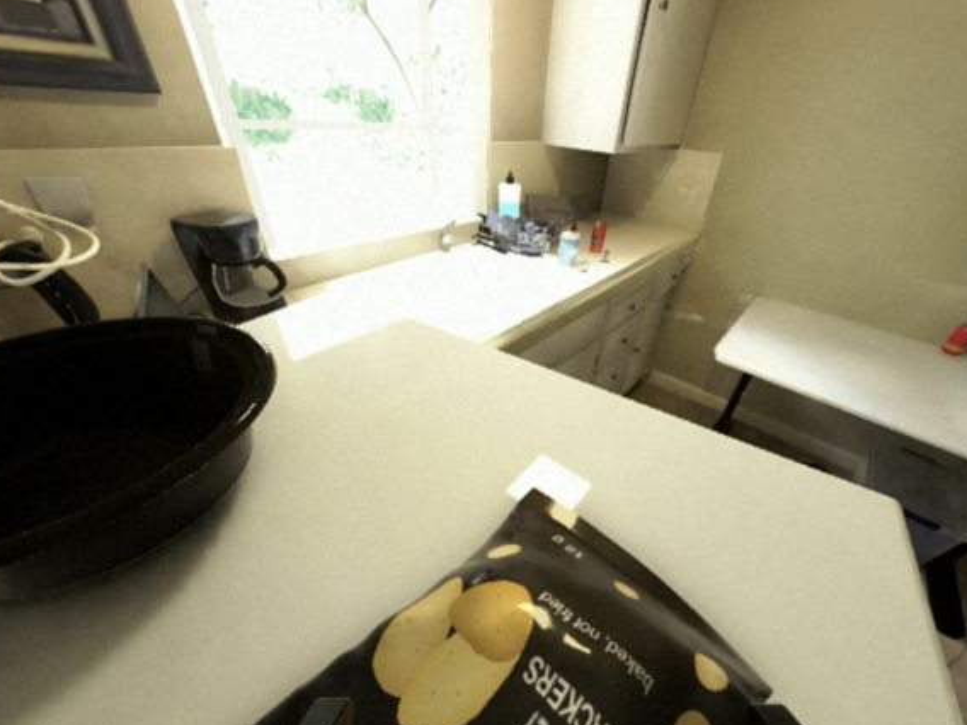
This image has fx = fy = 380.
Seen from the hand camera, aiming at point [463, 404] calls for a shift up.
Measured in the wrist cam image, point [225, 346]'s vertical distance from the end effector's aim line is 11 cm up.
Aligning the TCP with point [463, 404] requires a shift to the left.
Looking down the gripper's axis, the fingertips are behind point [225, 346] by 14 cm.
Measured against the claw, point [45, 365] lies left.
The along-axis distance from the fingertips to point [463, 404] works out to 19 cm.
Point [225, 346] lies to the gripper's left.
